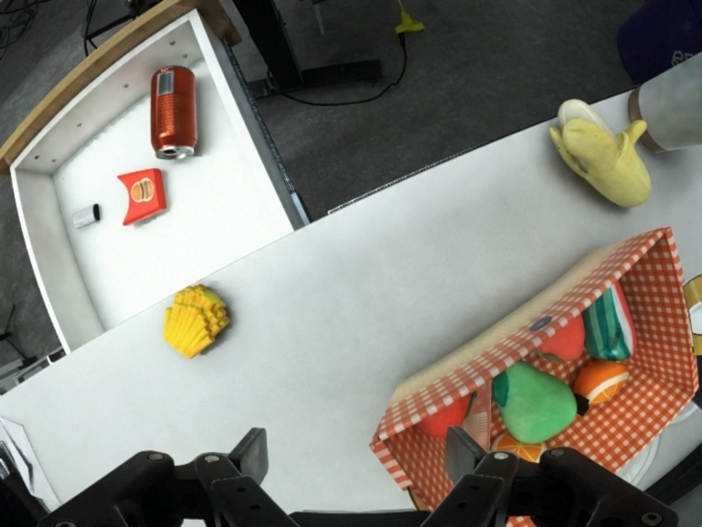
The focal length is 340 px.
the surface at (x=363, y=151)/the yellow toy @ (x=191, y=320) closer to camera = the yellow toy @ (x=191, y=320)
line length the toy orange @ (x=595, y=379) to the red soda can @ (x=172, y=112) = 0.546 m
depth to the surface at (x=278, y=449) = 0.295 m
